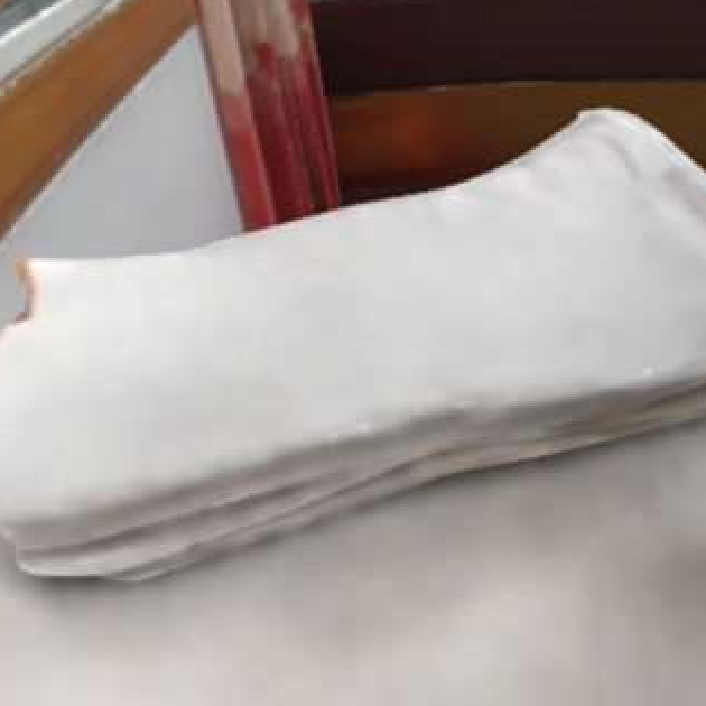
Q: Measure the straight-line distance from the folded white cloth @ column 559, row 290 to the surface at column 702, row 415. (Unit: cm)
A: 11.9 cm.
Q: How far is the surface at column 353, row 328 from the surface at column 45, row 146? (Unit: cm)
A: 60.6 cm.
Q: is the surface at column 353, row 328 more distant from the lens than the surface at column 45, row 146
A: No.
Q: Which is nearer to the camera, would you say: the surface at column 126, row 3 or the folded white cloth @ column 559, row 290?
A: The folded white cloth @ column 559, row 290.
